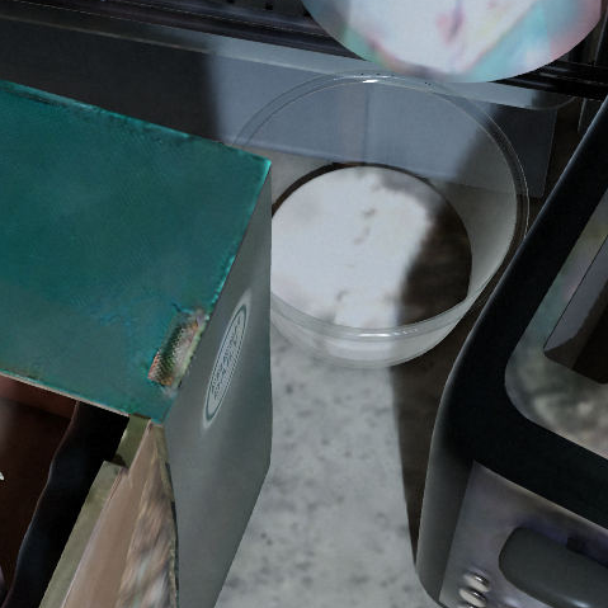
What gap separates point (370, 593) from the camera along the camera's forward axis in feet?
3.548

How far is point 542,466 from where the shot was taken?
0.906 metres

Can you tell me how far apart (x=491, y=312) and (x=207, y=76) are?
0.294 m

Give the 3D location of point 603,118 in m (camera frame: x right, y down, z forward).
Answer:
(0.117, -0.073, 0.972)

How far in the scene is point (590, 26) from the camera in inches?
42.88

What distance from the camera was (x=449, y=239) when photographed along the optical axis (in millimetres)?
1135

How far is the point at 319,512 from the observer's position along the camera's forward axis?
109.7cm

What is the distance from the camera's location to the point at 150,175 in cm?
83.8

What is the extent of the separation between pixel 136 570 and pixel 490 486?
0.144 m

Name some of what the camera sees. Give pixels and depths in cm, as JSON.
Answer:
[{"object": "dish rack", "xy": [248, 14], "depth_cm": 109.0}]

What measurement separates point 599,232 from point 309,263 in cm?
21.7

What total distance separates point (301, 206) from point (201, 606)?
0.207 m

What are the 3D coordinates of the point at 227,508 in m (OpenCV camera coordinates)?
(-0.031, 0.084, 1.011)

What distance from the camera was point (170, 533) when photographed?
0.899 metres

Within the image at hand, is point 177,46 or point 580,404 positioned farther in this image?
point 177,46

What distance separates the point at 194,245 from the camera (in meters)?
0.827
